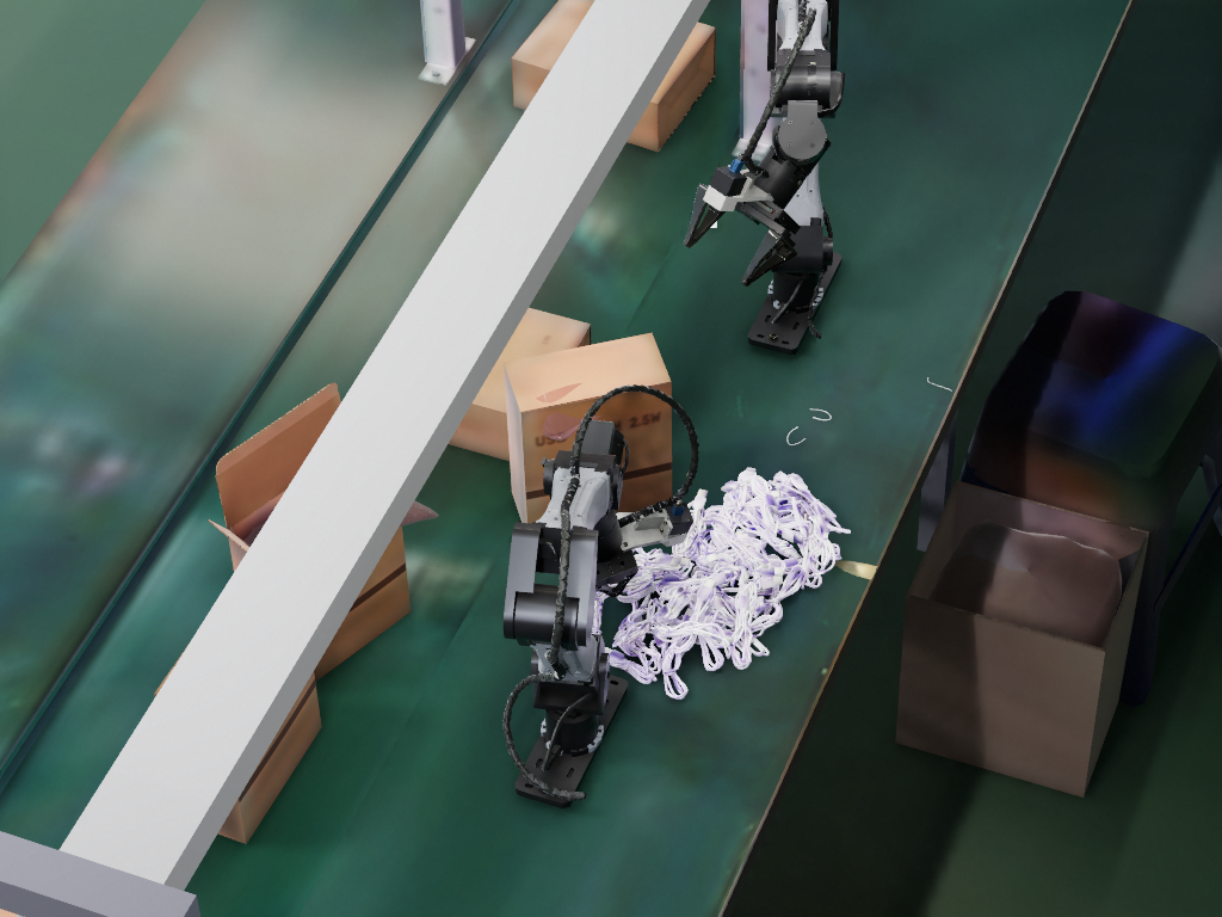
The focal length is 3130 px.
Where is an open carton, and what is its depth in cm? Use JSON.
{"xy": [1047, 598], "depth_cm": 442.2}
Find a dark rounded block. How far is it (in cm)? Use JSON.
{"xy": [1075, 395], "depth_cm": 455.3}
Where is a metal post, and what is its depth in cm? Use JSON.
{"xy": [440, 42], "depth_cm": 454.1}
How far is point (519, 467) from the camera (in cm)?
387.1
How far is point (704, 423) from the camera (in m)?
4.068
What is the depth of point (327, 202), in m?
4.378
